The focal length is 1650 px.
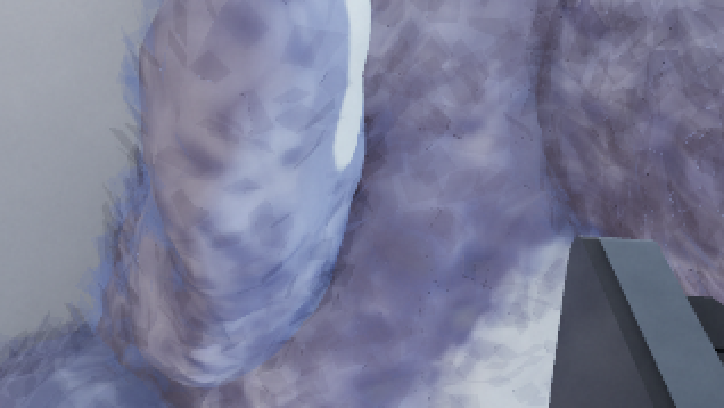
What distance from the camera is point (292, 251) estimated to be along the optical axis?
0.706 ft

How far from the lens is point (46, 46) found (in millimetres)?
338

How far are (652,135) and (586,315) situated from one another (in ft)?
0.267

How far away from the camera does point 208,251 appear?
8.25 inches

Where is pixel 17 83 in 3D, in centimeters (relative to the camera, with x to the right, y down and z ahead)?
(-7.2, -2.5, 34.2)

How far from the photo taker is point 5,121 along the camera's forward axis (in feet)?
1.132

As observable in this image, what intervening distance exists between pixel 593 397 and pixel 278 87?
6.6 cm

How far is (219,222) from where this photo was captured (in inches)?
8.00

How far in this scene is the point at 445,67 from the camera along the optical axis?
236 mm

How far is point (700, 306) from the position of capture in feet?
0.469

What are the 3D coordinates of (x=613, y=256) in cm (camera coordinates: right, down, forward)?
(2.1, 0.4, 14.1)

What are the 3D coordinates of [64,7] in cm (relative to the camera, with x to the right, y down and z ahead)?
(-6.1, -4.0, 33.5)

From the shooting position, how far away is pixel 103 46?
0.337m

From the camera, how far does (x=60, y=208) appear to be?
13.82 inches

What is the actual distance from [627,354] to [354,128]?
95 millimetres
